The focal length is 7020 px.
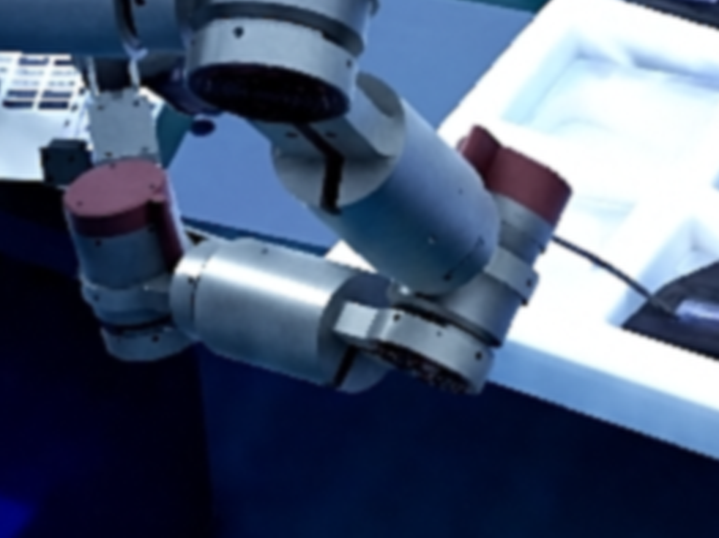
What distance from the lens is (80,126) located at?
472.1cm

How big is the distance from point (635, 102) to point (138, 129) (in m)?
0.403

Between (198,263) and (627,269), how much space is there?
0.408 metres

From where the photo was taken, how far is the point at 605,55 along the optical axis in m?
4.689

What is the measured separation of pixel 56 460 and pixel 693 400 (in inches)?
29.19

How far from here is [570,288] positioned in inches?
179.73

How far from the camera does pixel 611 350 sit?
443.2 centimetres

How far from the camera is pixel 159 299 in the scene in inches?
165.76

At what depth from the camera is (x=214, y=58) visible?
12.472ft

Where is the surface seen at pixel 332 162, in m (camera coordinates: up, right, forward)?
(0.060, -0.015, 3.937)

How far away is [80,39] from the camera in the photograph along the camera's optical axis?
151.91 inches

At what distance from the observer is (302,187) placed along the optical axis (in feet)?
12.856

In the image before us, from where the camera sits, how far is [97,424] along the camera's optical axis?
5.029m

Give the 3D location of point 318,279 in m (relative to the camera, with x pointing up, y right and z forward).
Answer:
(-0.006, -0.024, 4.113)

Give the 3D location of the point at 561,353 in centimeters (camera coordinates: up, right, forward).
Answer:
(-5.4, 12.8, 443.7)
